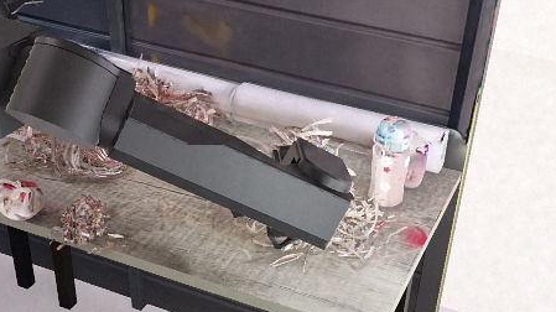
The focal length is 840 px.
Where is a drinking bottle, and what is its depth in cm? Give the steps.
Location: (390, 183)
Edge pixels: (371, 173), (404, 177)
Span in the image = √((404 - 371)² + (177 - 173)²) = 33 px
Real span ≈ 6.8 cm
Depth = focal length · real span / span in the image = 840 · 6.8 / 33 = 173.1 cm
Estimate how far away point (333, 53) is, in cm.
189.8
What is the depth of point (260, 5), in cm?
191.7
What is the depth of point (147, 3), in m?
2.04
